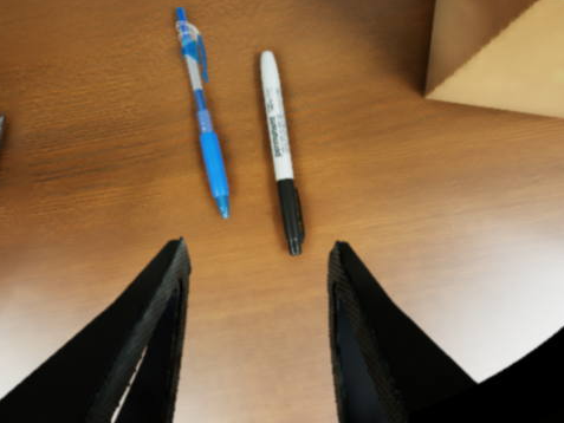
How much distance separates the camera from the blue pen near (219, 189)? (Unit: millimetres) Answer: 215 mm
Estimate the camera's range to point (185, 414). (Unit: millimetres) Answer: 218 mm
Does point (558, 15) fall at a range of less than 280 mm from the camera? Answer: Yes
